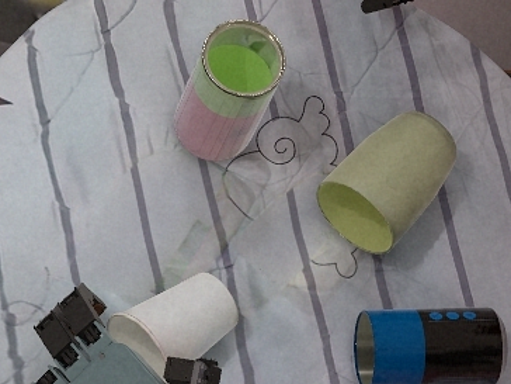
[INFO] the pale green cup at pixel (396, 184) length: 0.4 ft
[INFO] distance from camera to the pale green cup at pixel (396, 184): 8.8 ft
